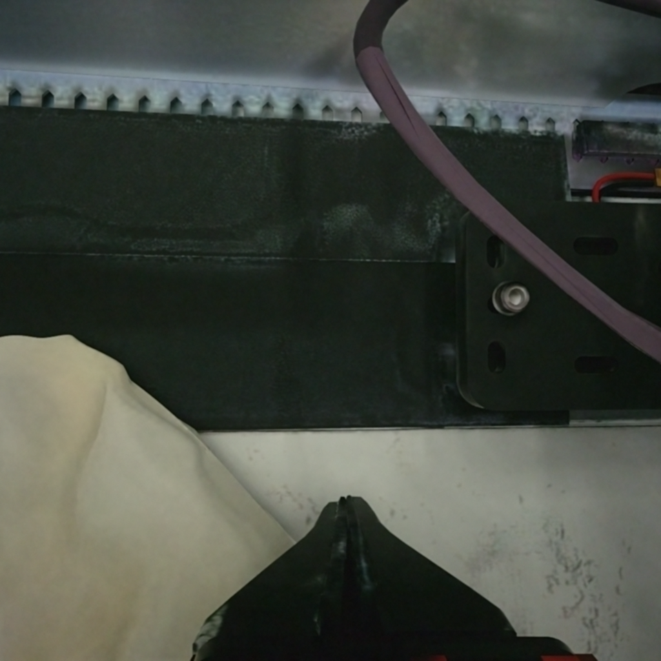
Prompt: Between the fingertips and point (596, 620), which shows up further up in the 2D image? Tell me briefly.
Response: The fingertips are further up in the 2D image.

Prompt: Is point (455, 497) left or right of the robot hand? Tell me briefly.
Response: Right, as far as I can tell.

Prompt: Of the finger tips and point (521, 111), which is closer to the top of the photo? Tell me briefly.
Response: Point (521, 111) is nearer the top of the photo than the finger tips.

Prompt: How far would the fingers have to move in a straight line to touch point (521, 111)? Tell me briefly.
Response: Around 173 millimetres, I'd say.

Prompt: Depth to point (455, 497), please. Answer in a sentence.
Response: Point (455, 497) sits about 202 millimetres away.

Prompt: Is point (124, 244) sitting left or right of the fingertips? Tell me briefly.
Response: Left, no doubt.

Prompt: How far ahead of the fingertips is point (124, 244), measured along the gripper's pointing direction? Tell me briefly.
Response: Still 22 millimetres.

